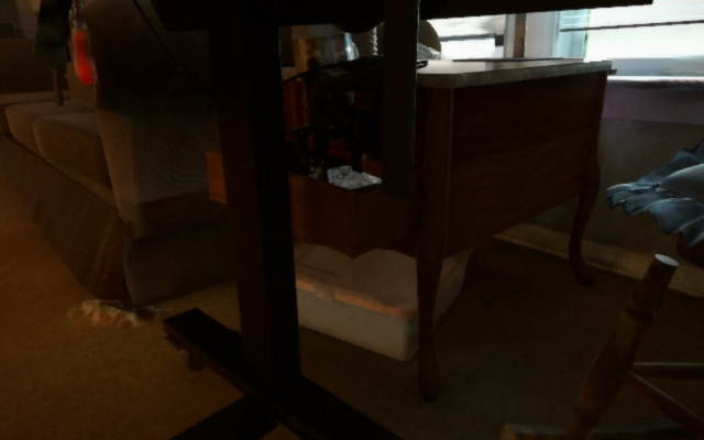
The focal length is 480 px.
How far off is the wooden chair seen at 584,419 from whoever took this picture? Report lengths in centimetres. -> 59.0 cm
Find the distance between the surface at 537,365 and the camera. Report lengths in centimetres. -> 91.1 cm
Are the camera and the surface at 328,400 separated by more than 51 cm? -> yes
